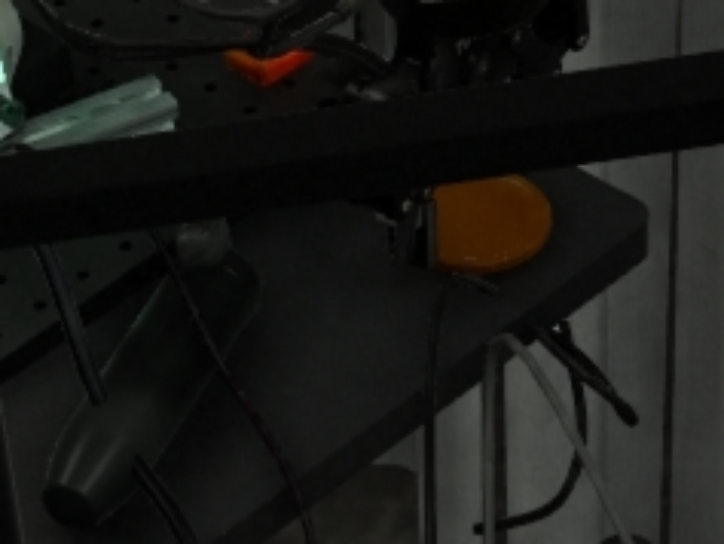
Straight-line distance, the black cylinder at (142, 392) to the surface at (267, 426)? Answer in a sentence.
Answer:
The distance separating the black cylinder at (142, 392) and the surface at (267, 426) is roughly 6 centimeters.
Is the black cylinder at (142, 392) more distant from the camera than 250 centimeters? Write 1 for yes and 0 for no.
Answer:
0
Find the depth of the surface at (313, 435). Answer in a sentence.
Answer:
From where the picture was taken, the surface at (313, 435) is about 140 centimeters away.
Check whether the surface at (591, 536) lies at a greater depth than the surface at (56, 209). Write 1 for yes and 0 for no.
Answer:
1
